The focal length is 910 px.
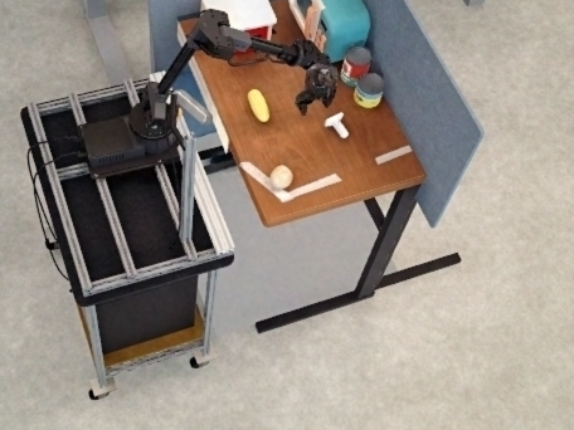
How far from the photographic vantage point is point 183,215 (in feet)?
5.962

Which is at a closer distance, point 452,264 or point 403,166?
point 403,166

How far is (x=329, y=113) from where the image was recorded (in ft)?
6.987

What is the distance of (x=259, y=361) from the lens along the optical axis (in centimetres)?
250.3

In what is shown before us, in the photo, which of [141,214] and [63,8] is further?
[63,8]

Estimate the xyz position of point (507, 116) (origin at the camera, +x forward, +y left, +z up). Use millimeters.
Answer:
(3037, -729, 326)

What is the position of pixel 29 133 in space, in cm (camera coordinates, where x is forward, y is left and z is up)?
(203.7, 58.0, 18.3)

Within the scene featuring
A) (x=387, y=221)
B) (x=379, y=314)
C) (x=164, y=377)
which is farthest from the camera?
(x=379, y=314)

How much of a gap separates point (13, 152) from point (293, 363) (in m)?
1.066

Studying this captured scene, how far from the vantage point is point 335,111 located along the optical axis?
2.135 metres

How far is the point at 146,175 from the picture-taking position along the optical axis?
201.8 centimetres

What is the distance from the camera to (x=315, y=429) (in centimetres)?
242.6

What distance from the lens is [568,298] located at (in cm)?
271.6

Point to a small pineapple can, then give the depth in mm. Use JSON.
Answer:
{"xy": [366, 98], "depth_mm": 2122}

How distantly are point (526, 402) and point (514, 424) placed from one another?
7.6cm

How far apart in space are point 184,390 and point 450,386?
2.394 ft

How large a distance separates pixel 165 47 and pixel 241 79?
26.3 cm

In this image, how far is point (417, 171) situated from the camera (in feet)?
6.811
